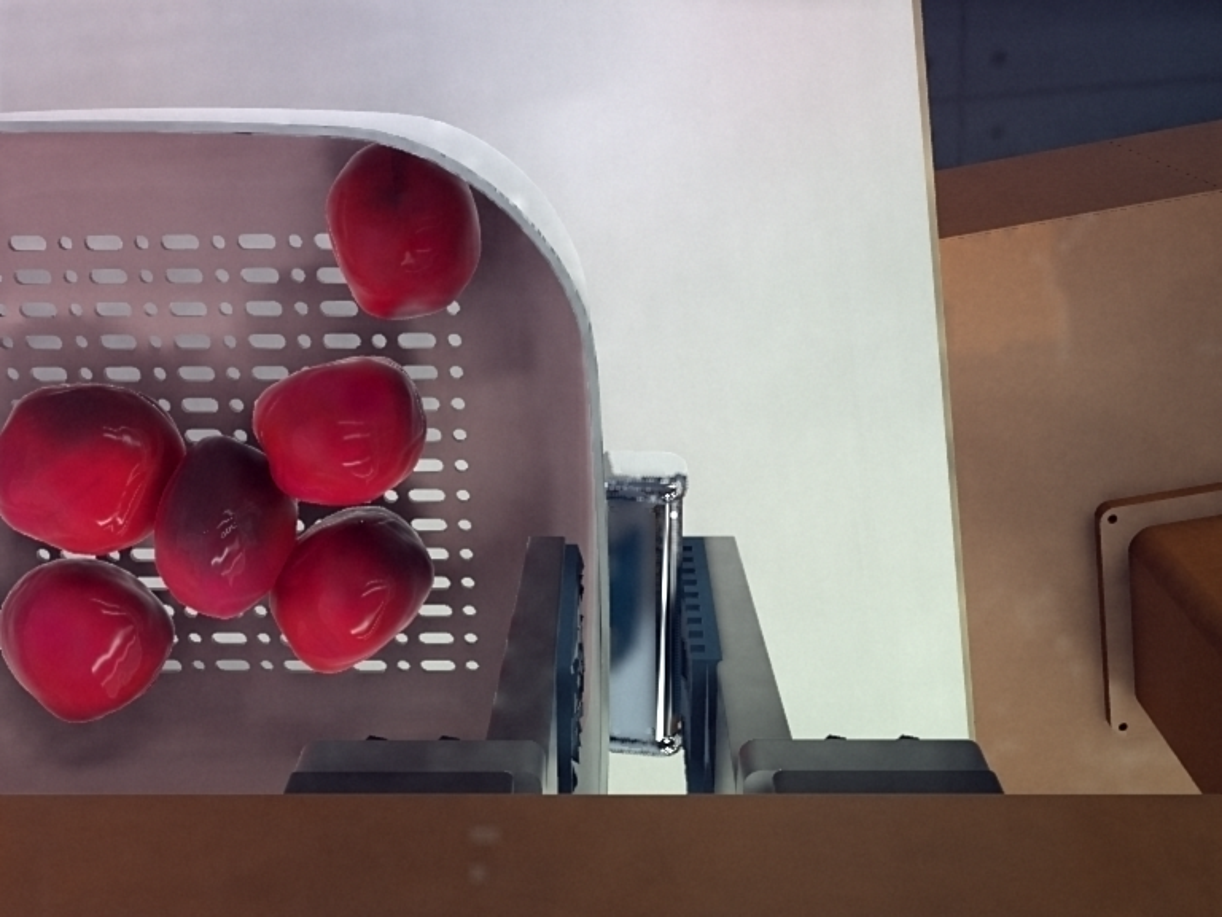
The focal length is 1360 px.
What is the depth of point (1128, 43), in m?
1.046
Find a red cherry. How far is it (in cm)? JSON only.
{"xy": [249, 543], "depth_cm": 23.8}
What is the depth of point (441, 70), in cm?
29.9
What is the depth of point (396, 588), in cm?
24.6
